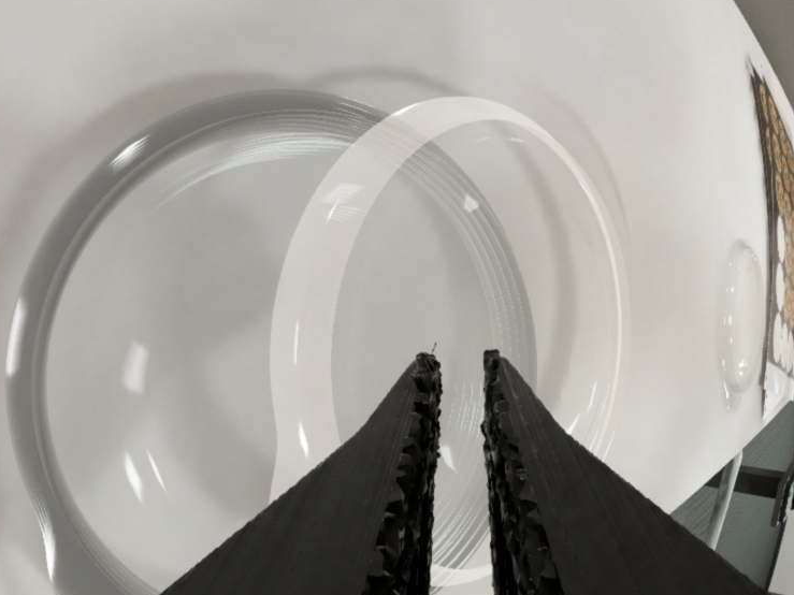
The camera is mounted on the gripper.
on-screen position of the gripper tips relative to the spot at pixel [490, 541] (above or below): above
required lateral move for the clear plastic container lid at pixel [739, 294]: right
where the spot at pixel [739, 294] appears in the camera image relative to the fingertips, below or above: above
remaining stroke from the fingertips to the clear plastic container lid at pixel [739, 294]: 8.9 in
